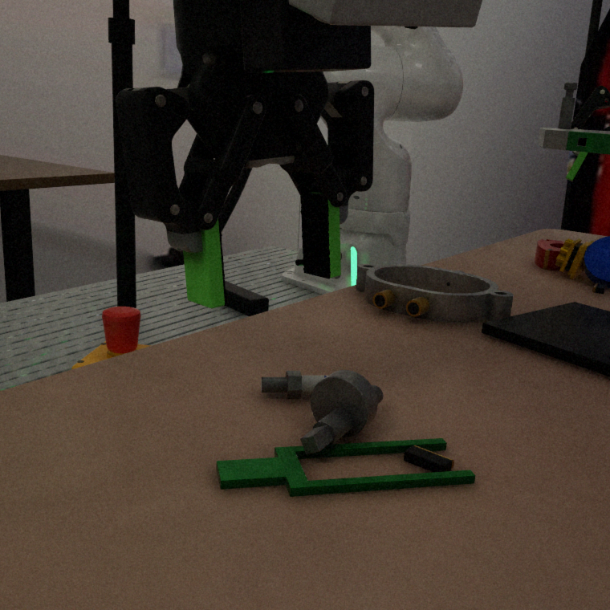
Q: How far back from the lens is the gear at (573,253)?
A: around 826 mm
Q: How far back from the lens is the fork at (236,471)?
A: around 352 mm
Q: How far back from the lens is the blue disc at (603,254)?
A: around 807 mm
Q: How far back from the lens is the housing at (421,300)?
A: around 629 mm
